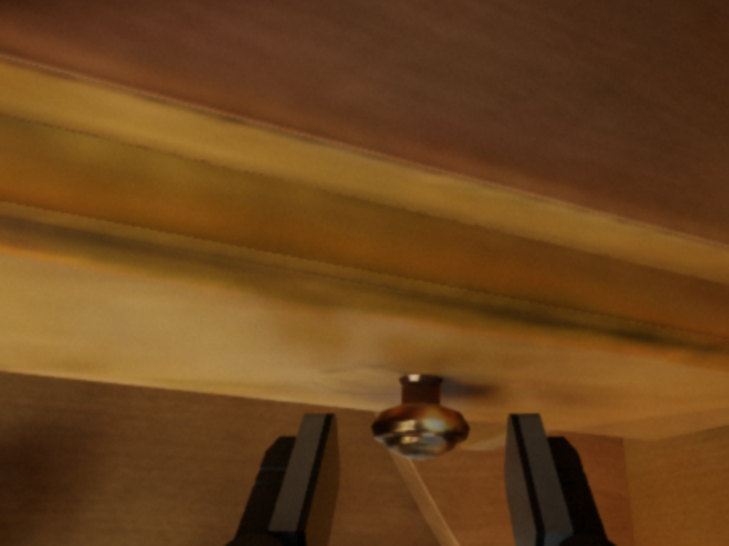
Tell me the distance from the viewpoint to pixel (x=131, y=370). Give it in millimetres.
From where the picture was taken, pixel (x=131, y=370) is about 152 millimeters away.
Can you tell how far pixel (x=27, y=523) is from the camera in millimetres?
Pixel (x=27, y=523) lies at roughly 280 millimeters from the camera.
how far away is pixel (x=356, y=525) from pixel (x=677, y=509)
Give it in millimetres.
Going straight from pixel (x=677, y=509) to pixel (x=356, y=525) covers 168 millimeters.
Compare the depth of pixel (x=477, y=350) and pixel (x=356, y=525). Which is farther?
Given pixel (x=477, y=350) and pixel (x=356, y=525), the farther one from the lens is pixel (x=356, y=525).
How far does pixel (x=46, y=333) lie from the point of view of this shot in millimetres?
The distance from the camera to pixel (x=46, y=333) is 129 millimeters.
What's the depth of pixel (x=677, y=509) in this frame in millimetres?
From the lens, pixel (x=677, y=509) is about 324 millimeters away.
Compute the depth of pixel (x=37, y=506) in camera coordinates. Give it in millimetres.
The distance between the lens and pixel (x=37, y=506) is 284 millimeters.
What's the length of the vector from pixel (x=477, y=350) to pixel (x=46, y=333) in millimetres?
The actual distance between pixel (x=477, y=350) and pixel (x=46, y=333) is close to 83 millimeters.
